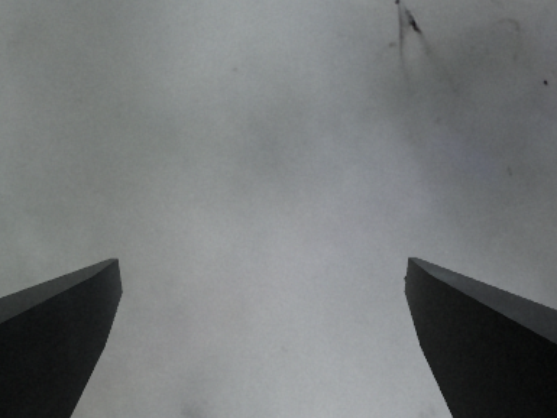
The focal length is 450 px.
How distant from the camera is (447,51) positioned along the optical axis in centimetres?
28.1

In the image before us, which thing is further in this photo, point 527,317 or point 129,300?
point 129,300

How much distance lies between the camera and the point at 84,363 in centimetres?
9.0

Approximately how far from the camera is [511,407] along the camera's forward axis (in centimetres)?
6.9

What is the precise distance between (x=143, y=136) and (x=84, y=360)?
0.563 feet

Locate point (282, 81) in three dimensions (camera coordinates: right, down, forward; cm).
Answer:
(0.2, -7.2, 26.2)

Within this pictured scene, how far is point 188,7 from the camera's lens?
264 mm

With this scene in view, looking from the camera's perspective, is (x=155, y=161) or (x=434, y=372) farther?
(x=155, y=161)

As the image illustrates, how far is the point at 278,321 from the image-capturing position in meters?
0.232

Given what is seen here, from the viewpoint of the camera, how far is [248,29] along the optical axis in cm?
26.6

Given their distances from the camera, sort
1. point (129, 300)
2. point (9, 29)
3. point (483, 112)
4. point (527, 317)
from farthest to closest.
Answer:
1. point (483, 112)
2. point (9, 29)
3. point (129, 300)
4. point (527, 317)

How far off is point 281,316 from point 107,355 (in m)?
0.088

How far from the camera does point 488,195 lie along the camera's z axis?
264mm

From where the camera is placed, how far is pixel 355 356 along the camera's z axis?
233 millimetres

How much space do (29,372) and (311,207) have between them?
0.611 ft

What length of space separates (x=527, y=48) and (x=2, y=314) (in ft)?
1.043

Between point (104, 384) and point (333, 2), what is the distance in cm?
24.7

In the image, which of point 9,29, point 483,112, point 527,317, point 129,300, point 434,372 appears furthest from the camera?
point 483,112

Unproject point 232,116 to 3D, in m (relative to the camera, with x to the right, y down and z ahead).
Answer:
(-0.026, -0.051, 0.253)

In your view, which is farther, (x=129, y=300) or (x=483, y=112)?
(x=483, y=112)

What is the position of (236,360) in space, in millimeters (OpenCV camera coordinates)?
(-21, 76, 224)

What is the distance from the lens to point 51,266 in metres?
0.222
